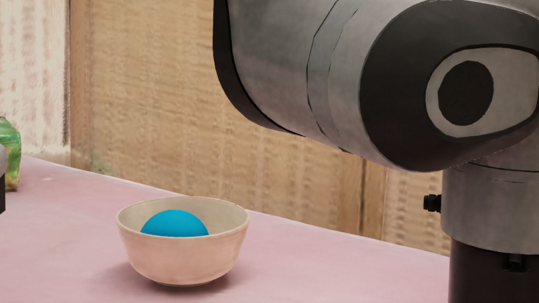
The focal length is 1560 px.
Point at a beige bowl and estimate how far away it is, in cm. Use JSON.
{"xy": [154, 254], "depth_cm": 129.3}
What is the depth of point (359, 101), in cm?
75.2
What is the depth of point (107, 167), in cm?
206.9
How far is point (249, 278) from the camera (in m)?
1.35
